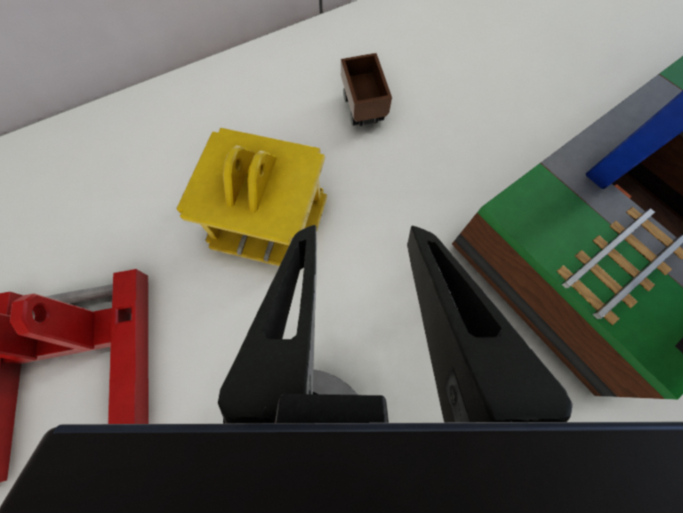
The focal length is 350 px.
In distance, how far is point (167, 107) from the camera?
26.6 centimetres

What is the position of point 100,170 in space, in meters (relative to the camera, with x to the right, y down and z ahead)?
(-0.175, -0.062, 0.246)

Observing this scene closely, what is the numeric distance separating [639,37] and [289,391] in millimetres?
403

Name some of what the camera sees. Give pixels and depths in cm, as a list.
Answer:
- tub [369,107]: 23.5 cm
- cage [233,166]: 17.1 cm

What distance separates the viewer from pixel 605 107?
269mm

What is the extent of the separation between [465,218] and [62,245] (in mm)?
270

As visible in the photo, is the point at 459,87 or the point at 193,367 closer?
the point at 193,367

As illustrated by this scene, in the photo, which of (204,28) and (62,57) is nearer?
(62,57)

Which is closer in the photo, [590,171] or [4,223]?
[590,171]

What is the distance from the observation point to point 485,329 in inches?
3.46

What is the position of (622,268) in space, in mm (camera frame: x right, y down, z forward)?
(133, 6, 168)

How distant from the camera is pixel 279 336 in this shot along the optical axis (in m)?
0.098

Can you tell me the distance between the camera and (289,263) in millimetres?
103

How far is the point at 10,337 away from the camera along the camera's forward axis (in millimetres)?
175

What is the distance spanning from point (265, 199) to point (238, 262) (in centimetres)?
5.8

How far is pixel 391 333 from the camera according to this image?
0.208 metres

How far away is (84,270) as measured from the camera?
0.719ft

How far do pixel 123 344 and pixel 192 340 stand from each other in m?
0.036
